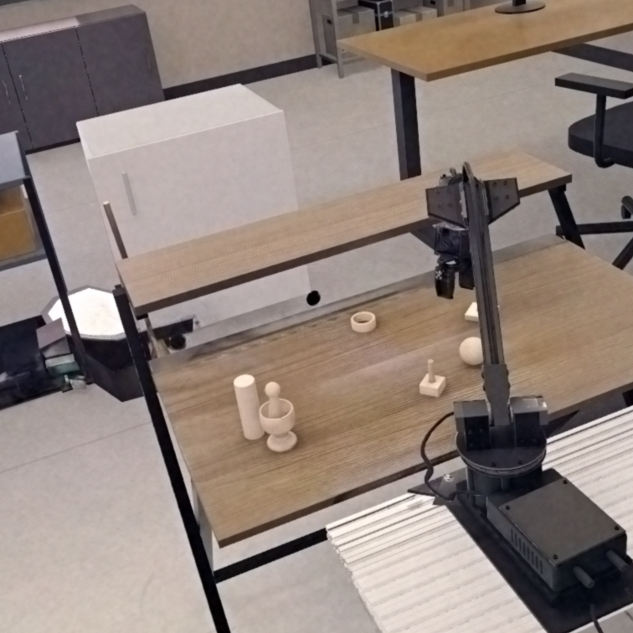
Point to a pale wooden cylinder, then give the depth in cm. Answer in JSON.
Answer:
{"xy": [251, 410], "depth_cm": 110.1}

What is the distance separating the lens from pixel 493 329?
0.904m

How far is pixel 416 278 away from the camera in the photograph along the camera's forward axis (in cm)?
146.5

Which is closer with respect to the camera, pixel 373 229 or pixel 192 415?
pixel 192 415

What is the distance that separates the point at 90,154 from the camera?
2470mm

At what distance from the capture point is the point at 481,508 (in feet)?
3.064

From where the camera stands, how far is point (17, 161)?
7.878 feet

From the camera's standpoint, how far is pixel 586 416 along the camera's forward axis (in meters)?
2.172

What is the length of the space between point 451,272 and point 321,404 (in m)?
0.279

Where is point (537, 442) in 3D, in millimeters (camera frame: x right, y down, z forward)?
(242, 138, 901)

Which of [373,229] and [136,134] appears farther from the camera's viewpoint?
[136,134]

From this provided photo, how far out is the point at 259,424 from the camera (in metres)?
1.119

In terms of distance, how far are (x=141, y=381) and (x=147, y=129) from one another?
4.698 ft

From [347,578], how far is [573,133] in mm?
2092

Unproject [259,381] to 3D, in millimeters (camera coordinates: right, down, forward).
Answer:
(-89, 100, 1244)

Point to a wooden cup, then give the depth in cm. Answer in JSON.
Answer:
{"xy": [277, 428], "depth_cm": 107.1}

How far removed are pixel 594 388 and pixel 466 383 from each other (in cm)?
17.3

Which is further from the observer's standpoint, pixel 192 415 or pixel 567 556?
pixel 192 415

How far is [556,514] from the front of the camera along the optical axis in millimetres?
859
